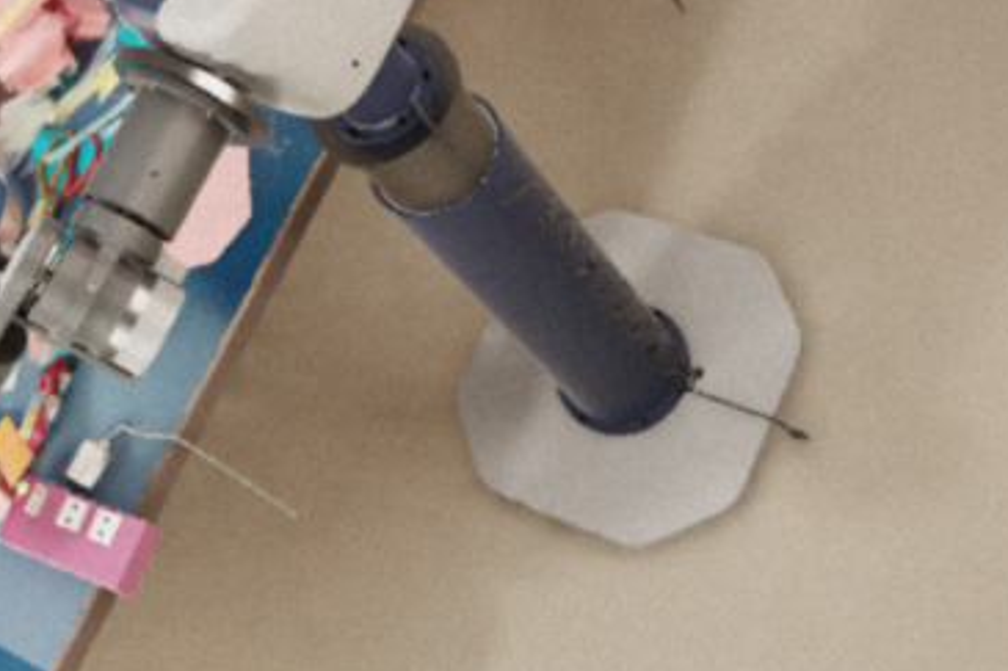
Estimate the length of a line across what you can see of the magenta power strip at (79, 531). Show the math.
Physical span ≈ 8.6 cm
Opposite edges: (63, 568), (93, 500)
Span in the image = √((93 - 63)² + (568 - 500)²) = 74 px
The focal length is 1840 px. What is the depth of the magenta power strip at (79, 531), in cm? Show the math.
Distance = focal length · physical span / span in the image = 1840 · 8.6 / 74 = 213.8 cm
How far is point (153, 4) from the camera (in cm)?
178.6
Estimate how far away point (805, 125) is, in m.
2.941
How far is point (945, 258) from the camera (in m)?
2.736
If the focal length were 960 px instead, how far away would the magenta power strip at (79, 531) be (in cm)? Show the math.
Distance = focal length · physical span / span in the image = 960 · 8.6 / 74 = 111.6 cm
